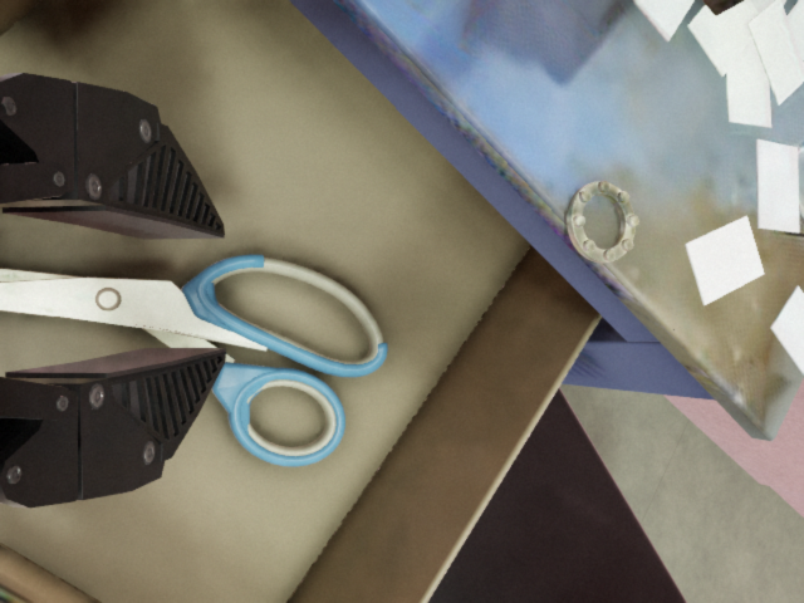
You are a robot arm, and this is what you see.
The blue handled scissors @ [167, 308] is on the left or the right of the end effector?
(A) left
(B) right
Answer:
A
Operator question: is the spot at [23, 270] on the right of the gripper?
(A) No
(B) Yes
Answer:
A
Which way should the end effector shift to line up with the spot at [283, 278], left or right?
(A) left
(B) right
Answer:
B
How far do the fingertips need to slide left or right to match up with the spot at [485, 328]?
(A) left: 98 mm
(B) right: 98 mm
Answer:
B
How far is the blue handled scissors @ [167, 308] from me, looking through this camera?
(A) 55 mm
(B) 237 mm
(C) 114 mm
(D) 493 mm
Answer:
B
Give the along-axis distance from the fingertip plane to the spot at [23, 270].
Answer:
8 mm
